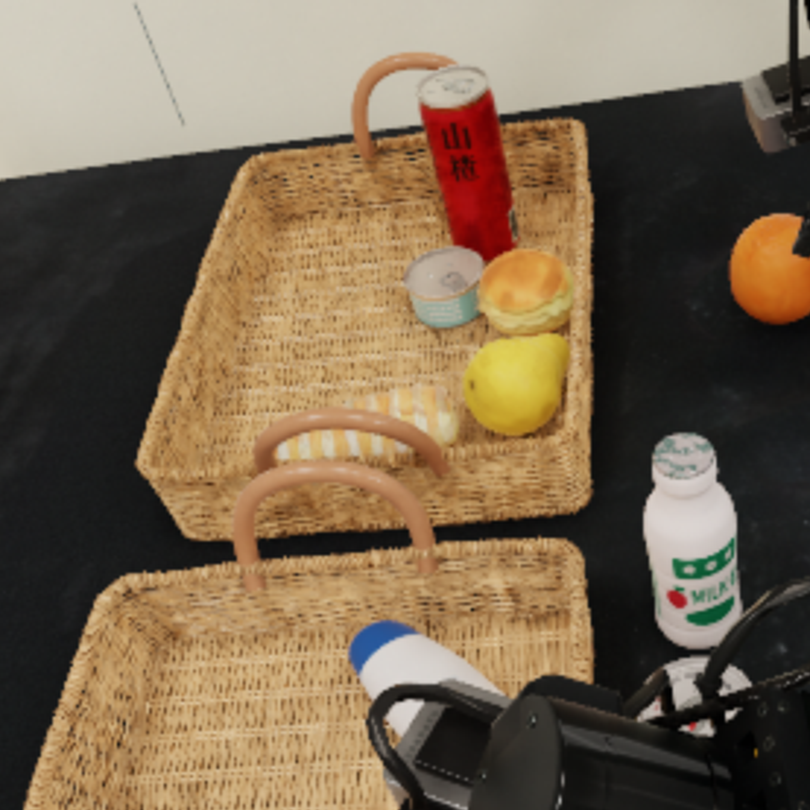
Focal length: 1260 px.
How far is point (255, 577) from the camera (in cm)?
72.8
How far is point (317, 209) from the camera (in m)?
1.076
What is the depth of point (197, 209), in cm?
112.2
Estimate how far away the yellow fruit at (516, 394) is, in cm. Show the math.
Real span ~ 6.4 cm
Edge pixels: (516, 336), (516, 434)
Span in the image = 434 - 336 = 98 px
Depth = focal length * real span / span in the image = 1260 * 6.4 / 98 = 82.3 cm
